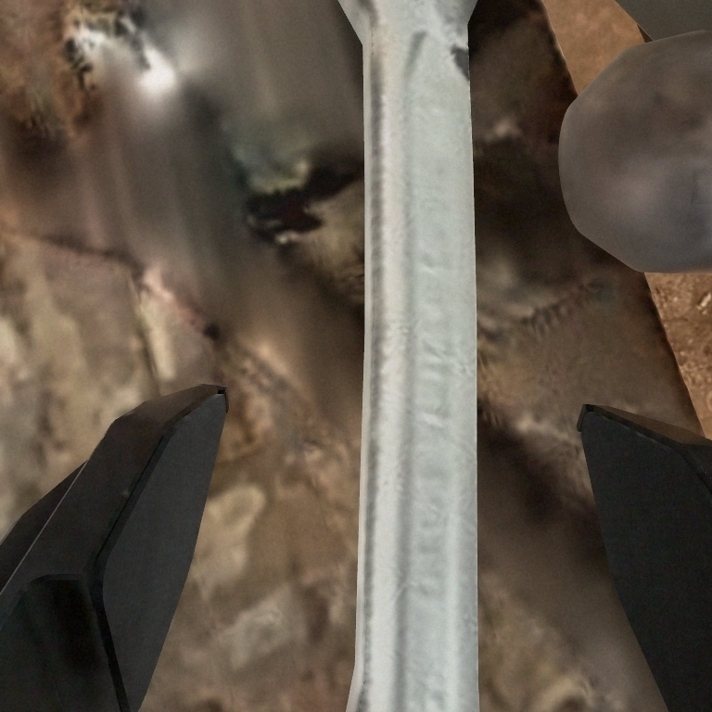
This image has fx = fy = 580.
Operator: Is the steel double ended wrench at pixel x=419, y=184 beyond where the jaws end up after a 0.4 inches advance along their pointing direction? Yes or no?
Robot: yes
Operator: Check: the spot at pixel x=688, y=20 lies to the left of the end effector? Yes or no?
Robot: no
Operator: How much reach is still needed along the approach axis to get level with the spot at pixel x=688, y=20? A rough figure will do. Reply in plain English.
Robot: To be level with the spot at pixel x=688, y=20, the gripper must still advance 2 inches.
Operator: Teleop check — nudging the hand 1 inch forward, would it still be short of the spot at pixel x=451, y=8? Yes or no?
Robot: yes
